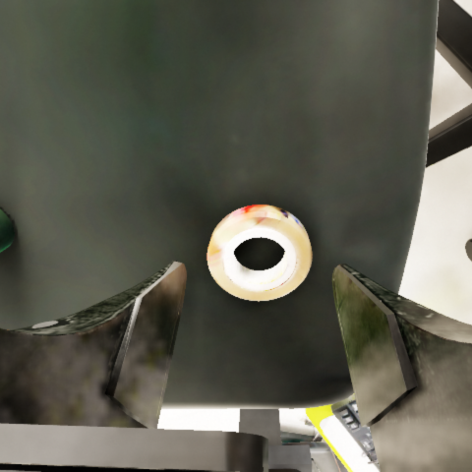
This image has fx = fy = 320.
Prompt: Are the gripper and the point at (306, 7) aligned to within 0.04 m?
Response: no

Prompt: Which way should the end effector shift to line up with the point at (78, 236), left or right?
Response: My answer: left.

Prompt: Still short of the point at (269, 139) after the jaws advance 0.06 m straight ahead?
Response: no

Prompt: fingers to the beige tape roll @ (283, 222) how far
Response: It measures 0.02 m.

